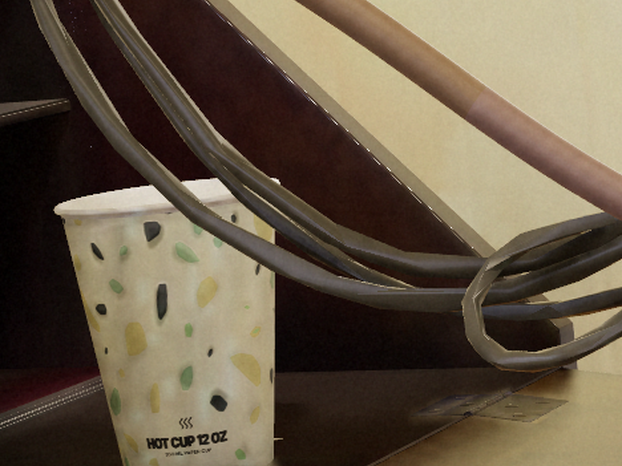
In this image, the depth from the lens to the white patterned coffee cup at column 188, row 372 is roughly 1.15 meters.
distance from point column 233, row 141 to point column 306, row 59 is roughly 0.49 meters
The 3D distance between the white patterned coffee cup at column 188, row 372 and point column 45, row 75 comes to 0.32 meters.
